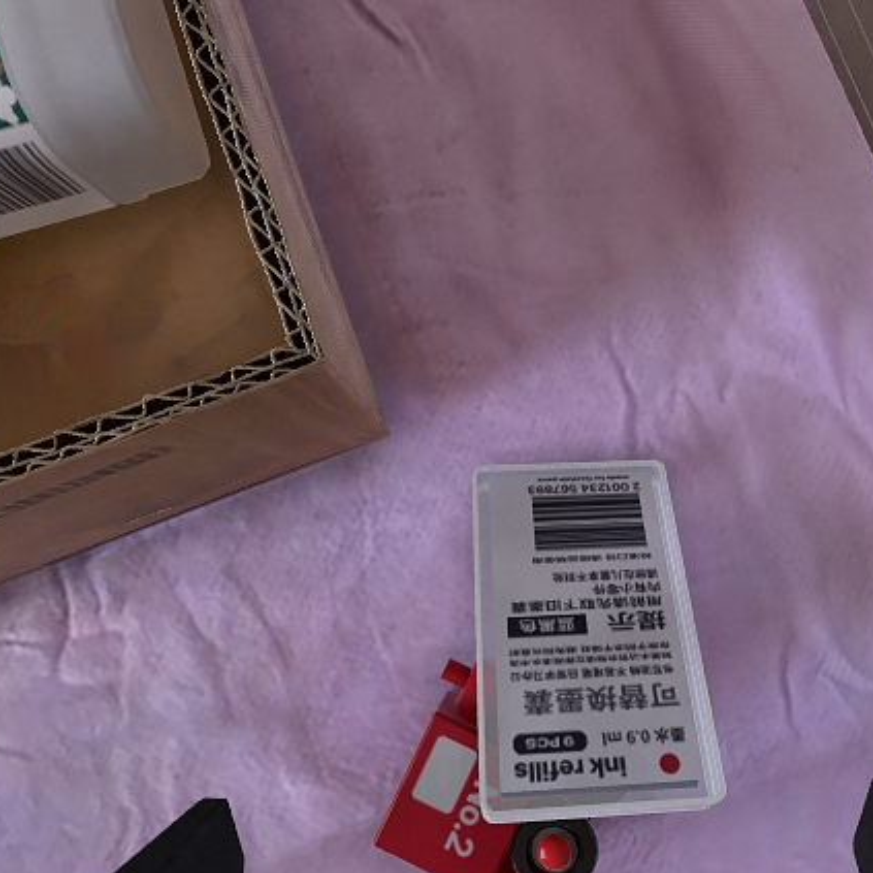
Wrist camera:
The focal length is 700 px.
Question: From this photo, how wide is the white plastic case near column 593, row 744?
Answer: 5.1 cm

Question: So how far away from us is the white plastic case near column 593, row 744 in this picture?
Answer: 15.0 cm

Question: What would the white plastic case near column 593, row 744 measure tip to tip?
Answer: 8.5 cm

